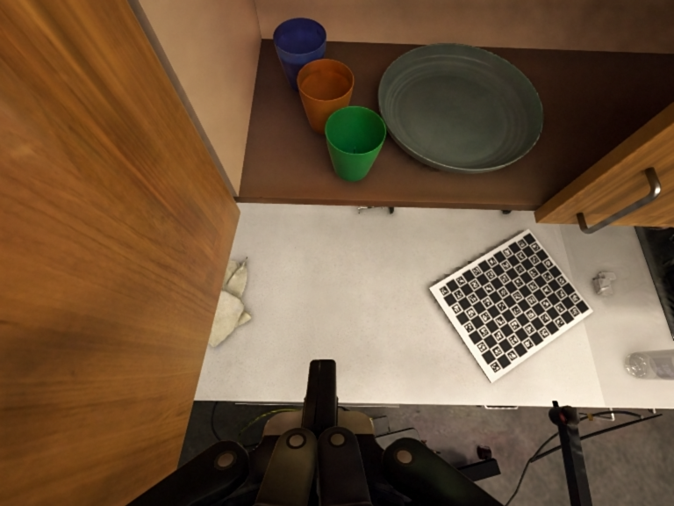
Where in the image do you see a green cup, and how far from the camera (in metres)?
[348, 136], 0.455 metres

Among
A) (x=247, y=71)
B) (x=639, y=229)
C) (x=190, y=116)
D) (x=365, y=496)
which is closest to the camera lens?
(x=365, y=496)

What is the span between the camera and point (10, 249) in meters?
0.15

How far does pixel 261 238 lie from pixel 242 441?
1127 mm

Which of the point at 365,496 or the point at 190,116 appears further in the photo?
the point at 190,116

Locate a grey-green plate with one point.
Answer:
(491, 115)

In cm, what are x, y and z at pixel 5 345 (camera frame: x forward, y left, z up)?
(15.1, 15.7, -4.4)

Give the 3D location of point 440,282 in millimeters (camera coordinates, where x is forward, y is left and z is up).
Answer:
(924, -302, -85)

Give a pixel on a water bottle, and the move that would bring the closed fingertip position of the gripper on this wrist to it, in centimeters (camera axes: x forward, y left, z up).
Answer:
(643,367), offset (67.9, -79.4, -24.0)

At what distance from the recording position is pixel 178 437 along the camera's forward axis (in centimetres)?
34.5

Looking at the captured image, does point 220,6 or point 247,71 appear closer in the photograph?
point 220,6

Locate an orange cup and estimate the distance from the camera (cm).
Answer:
[324, 93], 48.8 cm

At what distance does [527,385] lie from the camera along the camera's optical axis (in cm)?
85.4

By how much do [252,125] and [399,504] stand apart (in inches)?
20.34

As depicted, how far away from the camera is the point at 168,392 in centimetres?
31.1

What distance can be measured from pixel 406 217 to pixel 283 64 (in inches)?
25.62

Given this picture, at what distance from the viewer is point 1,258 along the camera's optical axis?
0.14 meters

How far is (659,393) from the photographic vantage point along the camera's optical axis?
33.66 inches

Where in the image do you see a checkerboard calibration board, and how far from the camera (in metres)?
(522,320), 0.904 metres

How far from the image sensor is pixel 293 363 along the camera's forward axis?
85.9 centimetres

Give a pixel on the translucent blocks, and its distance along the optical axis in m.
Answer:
(601, 284), 0.935 m

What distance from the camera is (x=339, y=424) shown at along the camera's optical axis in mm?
104

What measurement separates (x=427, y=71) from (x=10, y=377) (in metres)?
0.62
